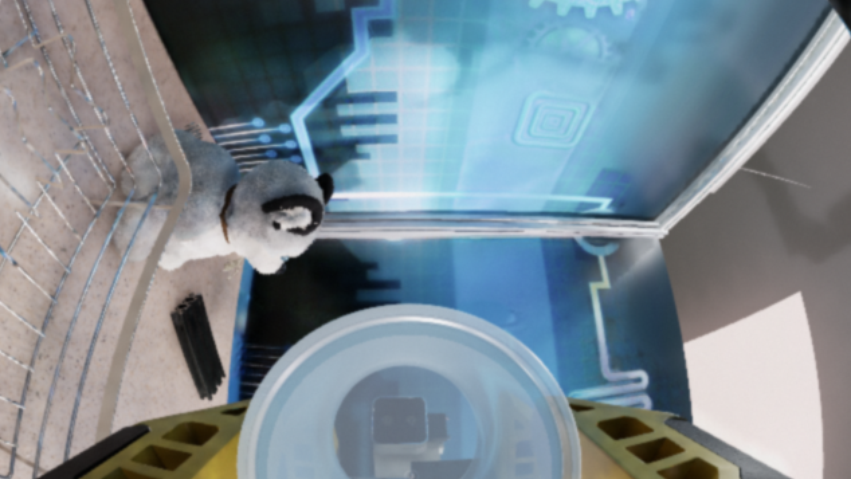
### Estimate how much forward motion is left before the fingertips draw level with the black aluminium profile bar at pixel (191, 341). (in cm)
About 29.0 centimetres.

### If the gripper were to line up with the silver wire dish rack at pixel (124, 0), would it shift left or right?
Left.

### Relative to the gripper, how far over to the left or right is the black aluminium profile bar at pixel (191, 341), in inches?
Left: 11.1 inches.

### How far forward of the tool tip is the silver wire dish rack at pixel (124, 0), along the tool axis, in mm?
About 140 millimetres.

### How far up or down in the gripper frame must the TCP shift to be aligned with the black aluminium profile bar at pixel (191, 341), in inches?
Down: 6.9 inches.

